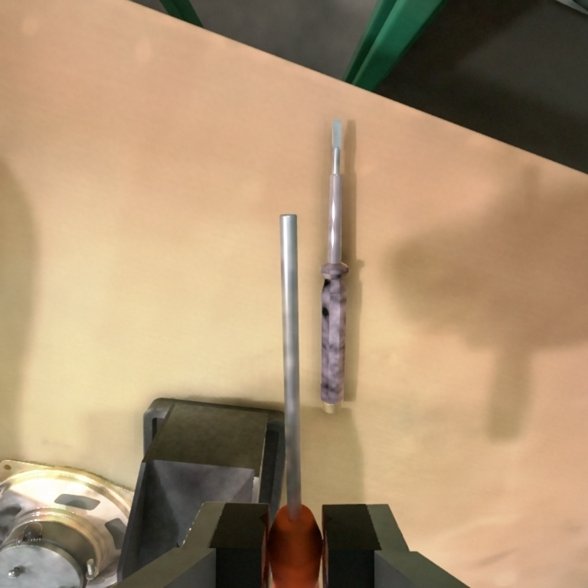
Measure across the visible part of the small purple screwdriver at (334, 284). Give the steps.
Physical span: about 13.1 cm
Edges: (334, 119), (334, 413)
Span in the image = 413 - 119 = 294 px
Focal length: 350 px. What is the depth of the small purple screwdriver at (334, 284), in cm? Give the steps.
Distance = focal length * physical span / span in the image = 350 * 13.1 / 294 = 15.6 cm
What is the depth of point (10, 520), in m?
0.198
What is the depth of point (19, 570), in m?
0.184
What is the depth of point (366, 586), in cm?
6.2
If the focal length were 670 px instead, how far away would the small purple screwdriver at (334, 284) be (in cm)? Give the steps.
Distance = focal length * physical span / span in the image = 670 * 13.1 / 294 = 29.9 cm
